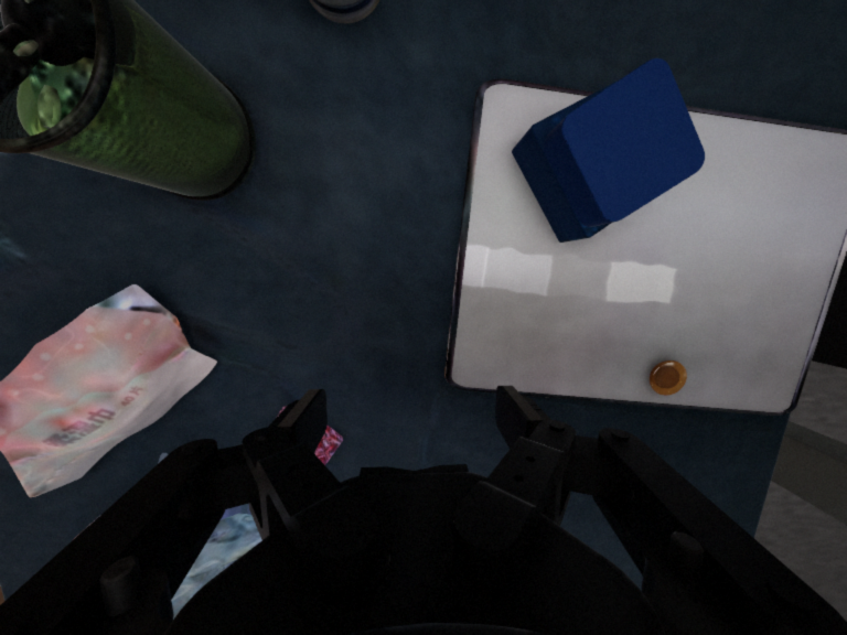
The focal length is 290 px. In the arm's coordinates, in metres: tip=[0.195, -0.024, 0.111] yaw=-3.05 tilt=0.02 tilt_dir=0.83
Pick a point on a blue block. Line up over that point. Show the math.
Blue block: at (570, 175)
Spot straight below the gripper: (413, 352)
Gap right in the image ≈ 0.089 m
Gap up in the image ≈ 0.120 m
Image right, in the arm's axes = (cos(yaw), sin(yaw)) = (cos(-3.05), sin(-3.05)) = (-0.996, -0.091)
Image up, in the arm's axes = (-sin(yaw), cos(yaw)) = (0.091, -0.996)
Move = gap right * image right + gap up * image up = 0.089 * (-0.996, -0.091) + 0.120 * (0.091, -0.996) = (-0.078, -0.128) m
New position = tip + move = (0.195, -0.024) + (-0.078, -0.128) = (0.117, -0.152) m
Length of the move = sqrt((-0.078)^2 + (-0.128)^2) = 0.150 m
Lined up before moving (within 0.02 m)? 0.150 >= 0.02, so no
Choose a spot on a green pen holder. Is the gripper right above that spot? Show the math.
Green pen holder: at (182, 140)
Spot straight below the gripper: (413, 352)
Gap right in the image ≈ -0.122 m
Gap up in the image ≈ 0.136 m
Image right, in the arm's axes = (cos(yaw), sin(yaw)) = (cos(-3.05), sin(-3.05)) = (-0.996, -0.091)
Image up, in the arm's axes = (-sin(yaw), cos(yaw)) = (0.091, -0.996)
Move = gap right * image right + gap up * image up = -0.122 * (-0.996, -0.091) + 0.136 * (0.091, -0.996) = (0.134, -0.124) m
New position = tip + move = (0.195, -0.024) + (0.134, -0.124) = (0.329, -0.148) m
Length of the move = sqrt(0.134^2 + (-0.124)^2) = 0.183 m
Lined up (within 0.02 m)? 0.183 >= 0.02, so no
